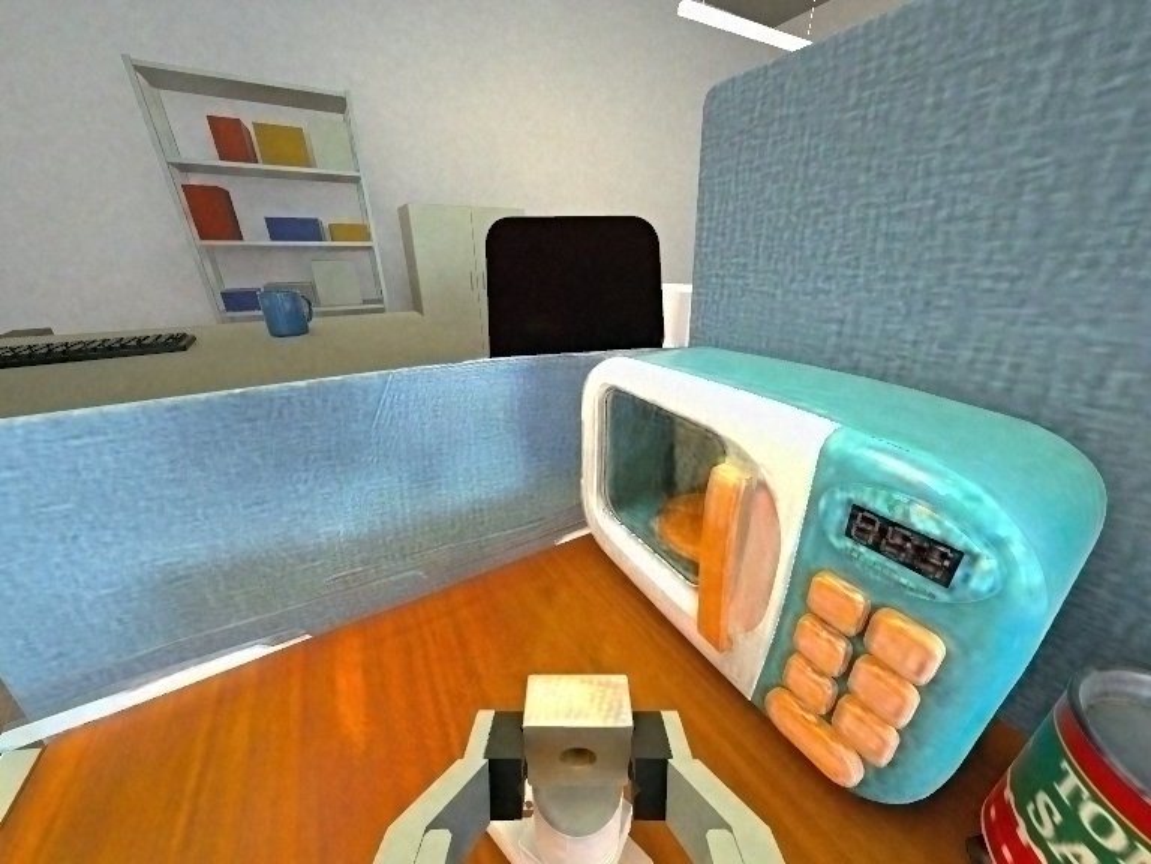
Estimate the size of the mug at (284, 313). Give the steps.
True size ~ 11.0 cm
Edges: (263, 315), (313, 311)
Size in pixels = sqrt((313 - 263)**2 + (315 - 311)**2) = 50 px
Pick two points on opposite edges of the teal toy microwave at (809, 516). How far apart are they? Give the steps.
True size ~ 16.3 cm
Edges: (723, 674), (884, 382)
Size in pixels = sqrt((884 - 723)**2 + (674 - 382)**2) = 333 px
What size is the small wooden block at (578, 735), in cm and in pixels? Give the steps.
True size ~ 3.2 cm
Edges: (578, 675), (578, 785)
Size in pixels = 785 - 675 = 110 px
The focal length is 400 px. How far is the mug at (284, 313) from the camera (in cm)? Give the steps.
Distance from the camera = focal length * true size / size in pixels = 400 * 11.0 / 50 = 88.0 cm
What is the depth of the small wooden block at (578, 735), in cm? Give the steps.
Distance from the camera = focal length * true size / size in pixels = 400 * 3.2 / 110 = 11.6 cm
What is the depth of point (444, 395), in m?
0.403
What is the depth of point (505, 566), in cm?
29.6
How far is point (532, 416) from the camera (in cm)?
43.9
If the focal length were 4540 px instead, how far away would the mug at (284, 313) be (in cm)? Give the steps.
Distance from the camera = focal length * true size / size in pixels = 4540 * 11.0 / 50 = 998.8 cm
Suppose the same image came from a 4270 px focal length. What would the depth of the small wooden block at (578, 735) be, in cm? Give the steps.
Distance from the camera = focal length * true size / size in pixels = 4270 * 3.2 / 110 = 124.2 cm
